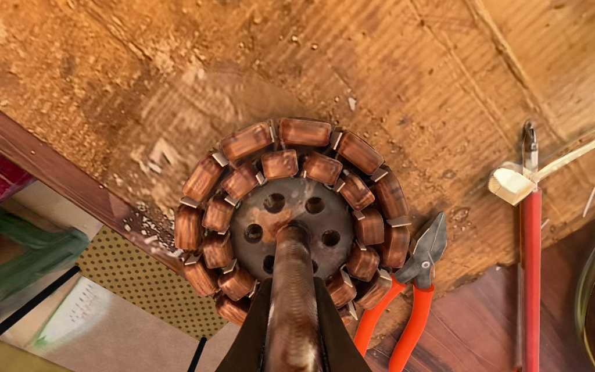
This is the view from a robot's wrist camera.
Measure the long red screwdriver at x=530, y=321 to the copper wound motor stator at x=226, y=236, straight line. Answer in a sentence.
It's about 26.9 centimeters.
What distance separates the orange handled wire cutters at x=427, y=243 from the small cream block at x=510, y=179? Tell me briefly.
About 6.9 centimeters, straight-line.
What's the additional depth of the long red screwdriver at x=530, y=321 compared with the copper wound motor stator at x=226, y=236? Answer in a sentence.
My estimate is 7.6 centimeters.
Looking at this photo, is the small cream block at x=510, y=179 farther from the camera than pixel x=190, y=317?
No
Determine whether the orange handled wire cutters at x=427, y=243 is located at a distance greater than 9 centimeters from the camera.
Yes
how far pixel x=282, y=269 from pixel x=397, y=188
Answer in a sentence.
My estimate is 7.1 centimeters.
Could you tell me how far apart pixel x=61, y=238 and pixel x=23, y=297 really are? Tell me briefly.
Approximately 23.6 centimeters.
